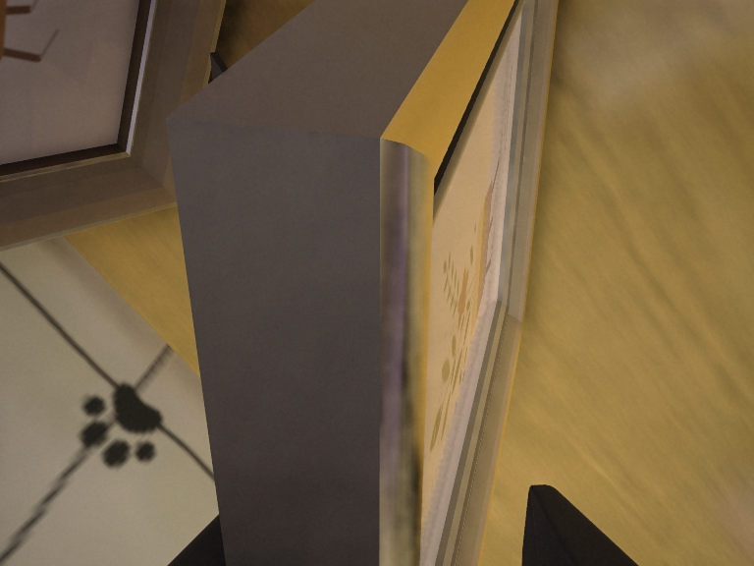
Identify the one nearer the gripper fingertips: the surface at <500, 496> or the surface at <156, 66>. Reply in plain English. Of the surface at <500, 496> and the surface at <156, 66>, the one the claw is nearest to is the surface at <156, 66>.
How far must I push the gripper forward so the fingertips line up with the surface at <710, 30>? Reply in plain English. In the gripper's forward direction, the gap from the tips to the surface at <710, 30> measures 14.5 cm.
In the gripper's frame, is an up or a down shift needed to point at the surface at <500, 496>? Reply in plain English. In the gripper's own frame, pointing straight at the surface at <500, 496> requires the gripper to move down.
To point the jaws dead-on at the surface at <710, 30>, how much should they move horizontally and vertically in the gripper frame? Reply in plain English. Aligning the claw with the surface at <710, 30> in the end effector's frame takes 8.3 cm right and 3.7 cm up.
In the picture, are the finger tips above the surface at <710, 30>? No.
